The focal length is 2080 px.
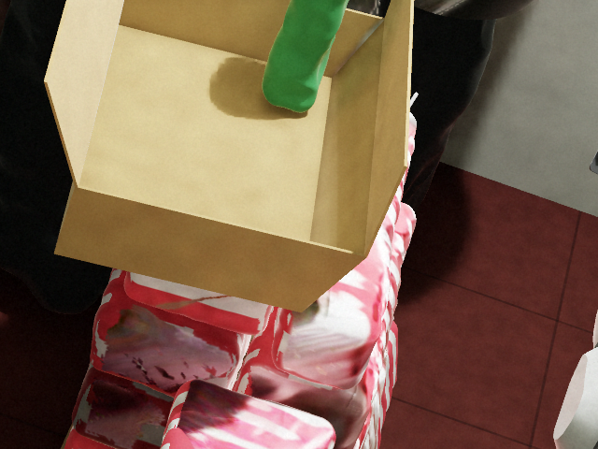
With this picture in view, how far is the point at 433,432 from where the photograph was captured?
3.27 meters

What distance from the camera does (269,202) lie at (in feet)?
8.58

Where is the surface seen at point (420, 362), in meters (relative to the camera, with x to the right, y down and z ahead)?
(0.196, 0.223, 3.369)

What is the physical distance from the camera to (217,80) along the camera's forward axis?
9.060 ft

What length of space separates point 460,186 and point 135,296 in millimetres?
1226

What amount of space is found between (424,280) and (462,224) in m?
0.17

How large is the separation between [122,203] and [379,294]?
1.163 feet

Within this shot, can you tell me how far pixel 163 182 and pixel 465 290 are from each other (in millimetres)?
1040

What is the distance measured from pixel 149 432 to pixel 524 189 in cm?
123.7

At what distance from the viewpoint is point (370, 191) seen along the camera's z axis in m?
2.50

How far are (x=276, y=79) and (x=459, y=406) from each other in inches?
32.76

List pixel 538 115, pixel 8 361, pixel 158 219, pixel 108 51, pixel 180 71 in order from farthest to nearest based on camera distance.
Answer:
pixel 538 115, pixel 8 361, pixel 180 71, pixel 108 51, pixel 158 219

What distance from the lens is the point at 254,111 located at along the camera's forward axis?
2.73 meters

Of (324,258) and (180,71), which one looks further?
(180,71)

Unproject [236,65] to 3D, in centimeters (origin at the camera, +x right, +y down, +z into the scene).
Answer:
(-8.4, -21.4, 279.5)

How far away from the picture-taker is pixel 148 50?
109.16 inches

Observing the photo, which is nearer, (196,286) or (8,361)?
(196,286)

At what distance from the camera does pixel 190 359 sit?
260.5 cm

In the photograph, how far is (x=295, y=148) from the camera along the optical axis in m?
2.70

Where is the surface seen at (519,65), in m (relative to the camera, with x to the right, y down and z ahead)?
(0.378, -0.272, 3.569)

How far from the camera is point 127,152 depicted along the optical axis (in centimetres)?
261.8

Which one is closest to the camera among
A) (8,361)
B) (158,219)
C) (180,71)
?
(158,219)
